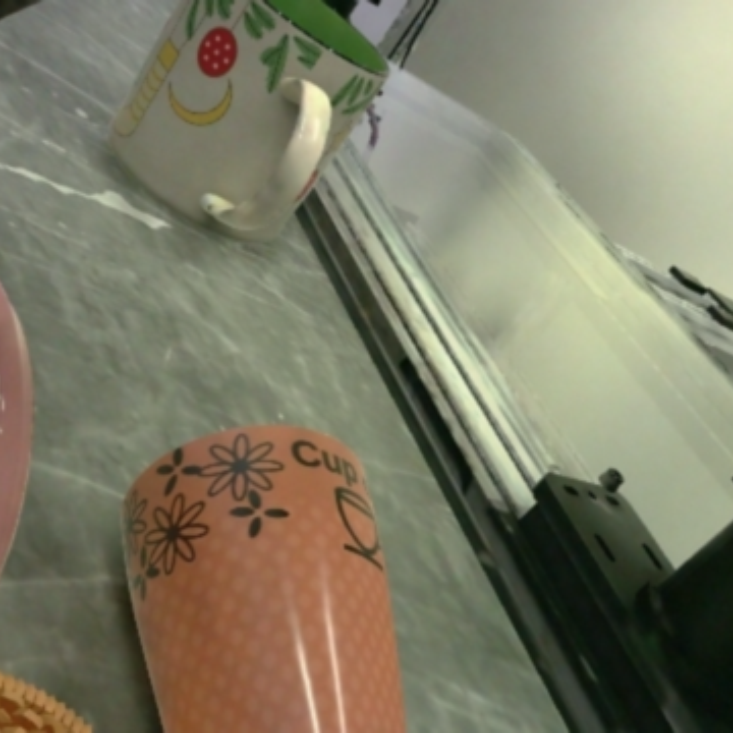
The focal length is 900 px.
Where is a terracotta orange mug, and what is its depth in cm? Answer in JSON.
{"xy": [261, 642], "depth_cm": 20.3}
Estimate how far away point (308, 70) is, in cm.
41.3
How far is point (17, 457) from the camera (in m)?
0.162
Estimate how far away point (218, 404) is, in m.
0.351
